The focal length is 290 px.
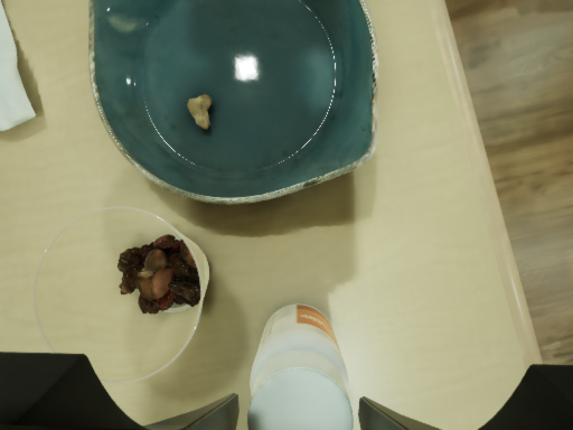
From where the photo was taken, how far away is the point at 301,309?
195 millimetres

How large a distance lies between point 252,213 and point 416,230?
0.120 m

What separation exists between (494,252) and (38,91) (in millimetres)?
360

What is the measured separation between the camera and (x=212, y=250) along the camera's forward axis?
21.6 cm

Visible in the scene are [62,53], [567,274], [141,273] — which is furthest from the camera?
[567,274]

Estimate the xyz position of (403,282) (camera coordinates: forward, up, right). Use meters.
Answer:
(0.210, -0.048, 0.084)

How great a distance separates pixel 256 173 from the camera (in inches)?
8.04

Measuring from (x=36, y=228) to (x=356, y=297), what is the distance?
24.4 cm

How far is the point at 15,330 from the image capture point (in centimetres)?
21.9

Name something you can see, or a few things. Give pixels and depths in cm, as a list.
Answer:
- cashew nut (199, 114): 19.6 cm
- dried fruit (186, 291): 19.4 cm
- almond (159, 281): 19.7 cm
- clear cup (74, 320): 16.5 cm

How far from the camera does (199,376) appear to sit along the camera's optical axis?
0.212m

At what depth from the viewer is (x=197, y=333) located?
0.214 meters

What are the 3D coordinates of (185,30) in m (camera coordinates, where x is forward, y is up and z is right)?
(0.211, 0.132, -0.073)

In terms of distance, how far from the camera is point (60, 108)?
0.739ft

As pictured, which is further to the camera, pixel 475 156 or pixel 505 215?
pixel 505 215

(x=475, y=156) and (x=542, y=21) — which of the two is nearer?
(x=475, y=156)

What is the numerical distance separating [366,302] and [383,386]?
5.9 cm

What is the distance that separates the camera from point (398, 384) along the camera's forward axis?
20.7 cm
